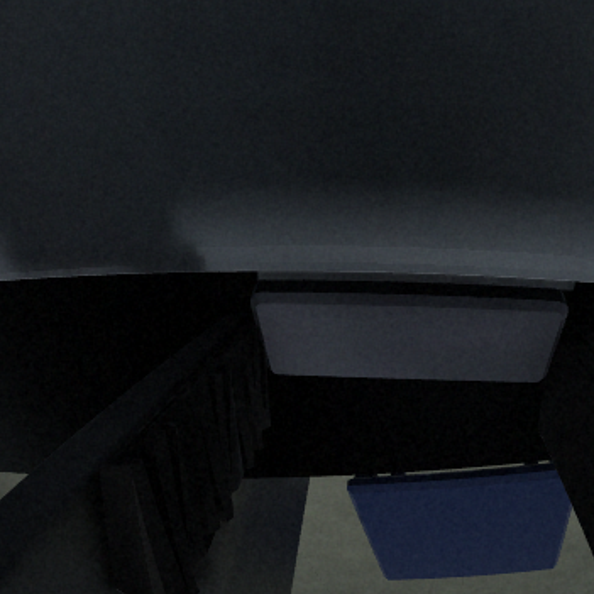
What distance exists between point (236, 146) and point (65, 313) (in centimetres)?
14.4

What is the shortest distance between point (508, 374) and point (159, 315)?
12.0 centimetres

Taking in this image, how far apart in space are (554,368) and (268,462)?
15.3 centimetres

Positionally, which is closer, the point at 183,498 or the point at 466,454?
the point at 183,498

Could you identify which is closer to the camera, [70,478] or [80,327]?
[70,478]

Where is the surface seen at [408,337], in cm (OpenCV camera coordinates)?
(1.7, 0.6, 7.4)

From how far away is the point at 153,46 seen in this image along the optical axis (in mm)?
52

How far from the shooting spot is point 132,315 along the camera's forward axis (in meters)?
0.17

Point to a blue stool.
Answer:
(434, 533)

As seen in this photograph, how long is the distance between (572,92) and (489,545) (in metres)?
0.82

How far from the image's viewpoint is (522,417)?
6.39 inches

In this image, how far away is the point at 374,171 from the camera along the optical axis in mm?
51

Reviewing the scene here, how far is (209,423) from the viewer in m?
0.06

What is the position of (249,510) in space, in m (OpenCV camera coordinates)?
(-0.034, 0.136, 0.304)

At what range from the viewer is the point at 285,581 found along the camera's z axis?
343 millimetres

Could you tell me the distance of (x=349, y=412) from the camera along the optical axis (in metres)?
0.17

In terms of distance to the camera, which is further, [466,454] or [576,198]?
[466,454]

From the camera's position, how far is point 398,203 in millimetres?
52
